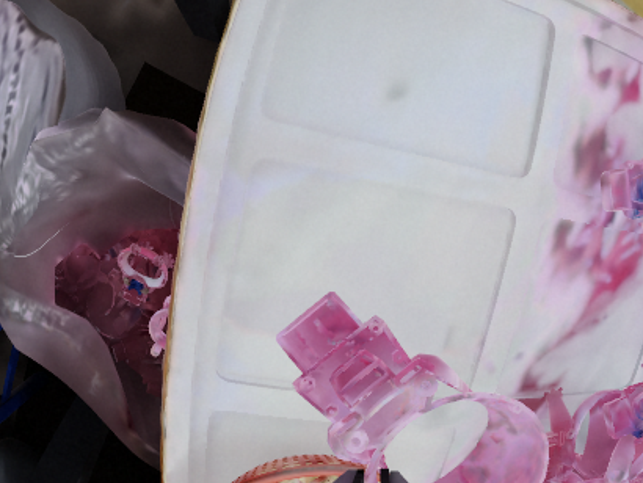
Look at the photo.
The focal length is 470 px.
The camera is separated from the spot at 237,91 by 20.2 cm.
The spot at 610,317 sits 27.5 cm from the camera.
The camera's distance to the spot at 427,301 comes out to 24.9 cm.
